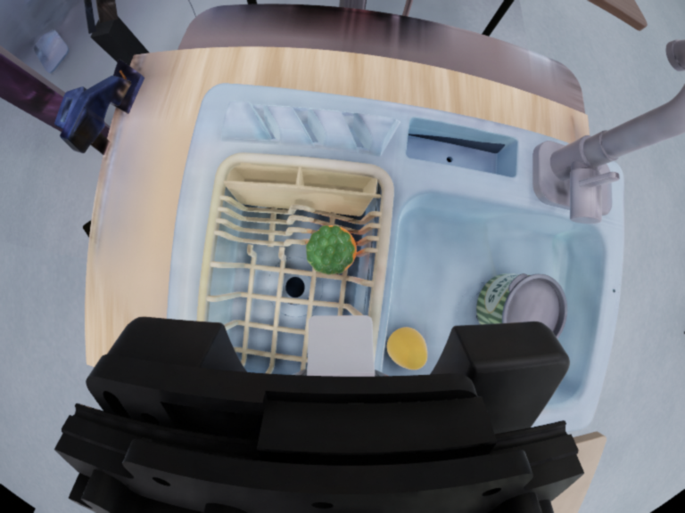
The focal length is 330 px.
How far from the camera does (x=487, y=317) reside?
263 millimetres

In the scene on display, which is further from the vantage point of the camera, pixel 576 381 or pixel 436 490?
pixel 576 381

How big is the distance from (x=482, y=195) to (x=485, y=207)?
0.063ft

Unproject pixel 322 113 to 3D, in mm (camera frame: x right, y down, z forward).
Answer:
(-14, -97, 211)

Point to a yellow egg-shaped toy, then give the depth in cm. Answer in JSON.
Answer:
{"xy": [408, 338], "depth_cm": 26.2}

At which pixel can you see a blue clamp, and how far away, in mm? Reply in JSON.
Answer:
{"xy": [86, 118], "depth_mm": 242}

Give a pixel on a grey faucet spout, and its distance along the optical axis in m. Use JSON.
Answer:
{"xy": [658, 126], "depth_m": 0.114}

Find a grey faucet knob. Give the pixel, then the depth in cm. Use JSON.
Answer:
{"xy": [591, 181], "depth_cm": 17.5}

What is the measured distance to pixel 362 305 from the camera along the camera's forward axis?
0.239 m

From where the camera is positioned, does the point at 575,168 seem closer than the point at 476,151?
Yes

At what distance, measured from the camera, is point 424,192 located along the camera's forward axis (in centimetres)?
23.7

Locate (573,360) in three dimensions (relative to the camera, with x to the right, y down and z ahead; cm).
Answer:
(22.5, 10.1, 25.9)

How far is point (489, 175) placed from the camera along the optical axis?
0.234 metres

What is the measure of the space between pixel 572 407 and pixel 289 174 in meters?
0.325

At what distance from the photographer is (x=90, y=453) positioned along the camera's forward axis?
3.3cm

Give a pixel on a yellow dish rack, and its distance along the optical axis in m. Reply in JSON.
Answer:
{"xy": [274, 171], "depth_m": 0.239}

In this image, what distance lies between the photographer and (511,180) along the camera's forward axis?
0.235 m

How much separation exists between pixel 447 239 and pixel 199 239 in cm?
20.8

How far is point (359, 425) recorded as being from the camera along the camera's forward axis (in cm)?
3.7

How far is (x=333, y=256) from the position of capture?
0.727 ft

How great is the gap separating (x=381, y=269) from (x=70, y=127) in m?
0.325

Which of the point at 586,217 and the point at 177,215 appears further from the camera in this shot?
the point at 177,215
